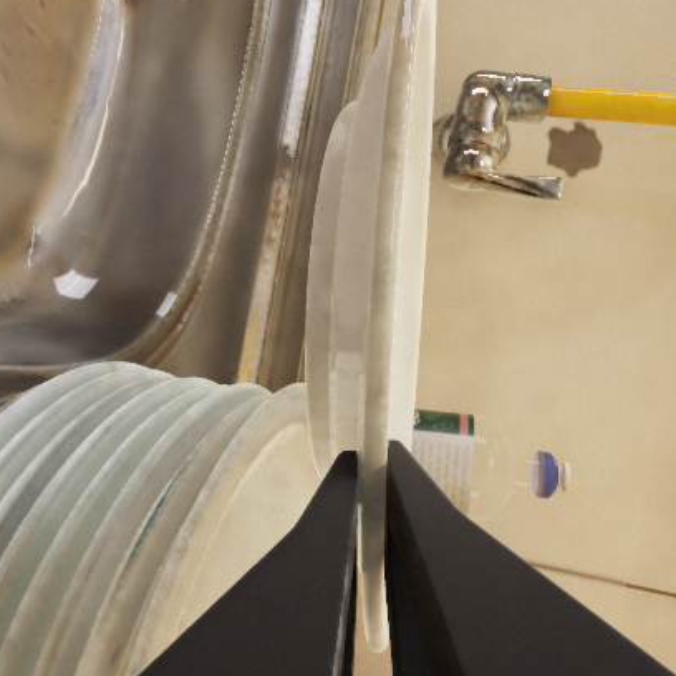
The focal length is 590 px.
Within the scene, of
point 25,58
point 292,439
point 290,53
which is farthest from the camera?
point 290,53

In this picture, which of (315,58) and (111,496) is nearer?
(111,496)

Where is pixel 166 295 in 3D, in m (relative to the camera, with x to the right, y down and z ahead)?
(-0.102, -0.025, 0.355)

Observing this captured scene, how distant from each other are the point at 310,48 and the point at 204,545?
0.439 metres

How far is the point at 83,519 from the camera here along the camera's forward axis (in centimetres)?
16.0

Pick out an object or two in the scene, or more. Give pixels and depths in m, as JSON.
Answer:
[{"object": "white plate", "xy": [396, 140], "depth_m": 0.091}, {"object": "tap lever", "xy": [461, 163], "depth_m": 0.380}]

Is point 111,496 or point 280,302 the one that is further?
point 280,302

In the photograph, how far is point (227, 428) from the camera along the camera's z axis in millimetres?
185

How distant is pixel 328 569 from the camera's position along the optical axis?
6.6 cm

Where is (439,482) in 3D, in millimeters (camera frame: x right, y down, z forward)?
(57, 81, 326)

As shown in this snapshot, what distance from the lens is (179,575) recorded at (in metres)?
0.141

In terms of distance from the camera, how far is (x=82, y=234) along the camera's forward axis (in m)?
0.372

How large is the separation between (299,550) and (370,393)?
0.095 ft

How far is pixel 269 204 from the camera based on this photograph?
1.507ft

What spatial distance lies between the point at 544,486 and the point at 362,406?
0.870 ft

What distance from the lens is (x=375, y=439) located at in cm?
9.3

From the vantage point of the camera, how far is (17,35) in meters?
0.336

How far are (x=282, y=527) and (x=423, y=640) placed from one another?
0.644ft
